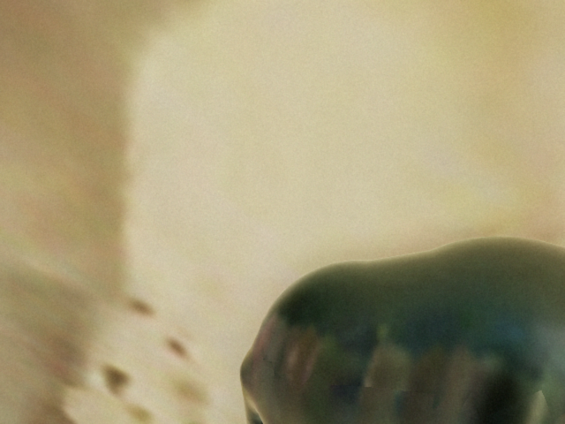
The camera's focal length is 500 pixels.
Question: Check whether the distance from the camera to the spot at (492, 410) is below 2 centimetres. (Y/N)
Answer: N

Question: How far back from the lens is the spot at (258, 405)? Tell me briefly.
Answer: From where the picture was taken, the spot at (258, 405) is about 6.5 centimetres away.

Question: the depth at the spot at (318, 354)? Tell me briefly.
Answer: The distance between the lens and the spot at (318, 354) is 5.8 centimetres.

Question: Range to the spot at (429, 263)? Tell me briefly.
Answer: The distance between the lens and the spot at (429, 263) is 6.2 centimetres.

